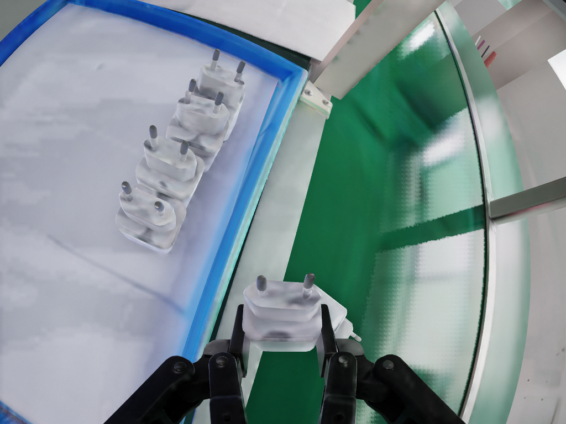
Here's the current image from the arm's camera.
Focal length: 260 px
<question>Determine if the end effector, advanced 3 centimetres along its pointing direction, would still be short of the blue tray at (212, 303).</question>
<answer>no</answer>
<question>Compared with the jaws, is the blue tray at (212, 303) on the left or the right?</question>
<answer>left</answer>
